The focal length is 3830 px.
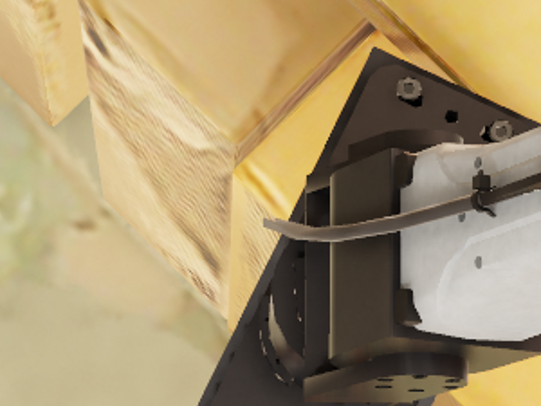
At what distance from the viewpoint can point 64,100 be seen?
2507 mm

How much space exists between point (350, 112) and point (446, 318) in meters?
0.206

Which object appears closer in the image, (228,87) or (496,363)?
(496,363)

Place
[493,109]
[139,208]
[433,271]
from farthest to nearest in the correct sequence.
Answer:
[139,208], [493,109], [433,271]

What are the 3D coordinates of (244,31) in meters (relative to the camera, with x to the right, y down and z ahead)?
(-0.014, -0.092, 2.053)

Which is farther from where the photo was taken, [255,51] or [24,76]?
[24,76]

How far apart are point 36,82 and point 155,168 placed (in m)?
0.194

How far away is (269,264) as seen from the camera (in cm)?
146.4

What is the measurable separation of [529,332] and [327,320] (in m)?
0.099

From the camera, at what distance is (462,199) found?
4.121 ft

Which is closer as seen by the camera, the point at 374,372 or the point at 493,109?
the point at 374,372

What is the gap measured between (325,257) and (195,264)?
3.491 feet

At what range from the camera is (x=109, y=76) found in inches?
85.44

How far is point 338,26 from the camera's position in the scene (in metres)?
2.055

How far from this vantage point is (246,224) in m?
2.161

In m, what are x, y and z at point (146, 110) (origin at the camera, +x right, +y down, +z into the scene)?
(-0.070, -0.052, 2.161)

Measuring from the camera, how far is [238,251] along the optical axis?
2250 millimetres

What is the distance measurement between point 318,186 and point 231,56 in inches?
26.64

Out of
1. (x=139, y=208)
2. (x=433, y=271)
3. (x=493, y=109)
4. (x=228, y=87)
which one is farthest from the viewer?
(x=139, y=208)

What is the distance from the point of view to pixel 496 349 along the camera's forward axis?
4.321 feet

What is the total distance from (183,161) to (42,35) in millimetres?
177

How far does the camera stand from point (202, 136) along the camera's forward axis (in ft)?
6.855

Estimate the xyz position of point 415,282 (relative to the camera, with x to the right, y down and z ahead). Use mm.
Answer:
(49, 27, 1293)
